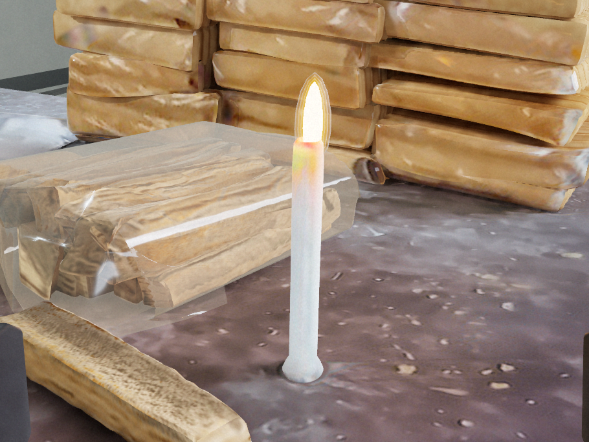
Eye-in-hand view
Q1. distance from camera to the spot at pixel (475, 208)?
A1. about 747 mm

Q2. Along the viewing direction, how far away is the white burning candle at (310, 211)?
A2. about 414 mm

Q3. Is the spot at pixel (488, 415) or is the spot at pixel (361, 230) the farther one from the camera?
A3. the spot at pixel (361, 230)

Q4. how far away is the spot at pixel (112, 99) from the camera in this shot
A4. about 898 mm

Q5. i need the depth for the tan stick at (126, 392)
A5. about 390 mm

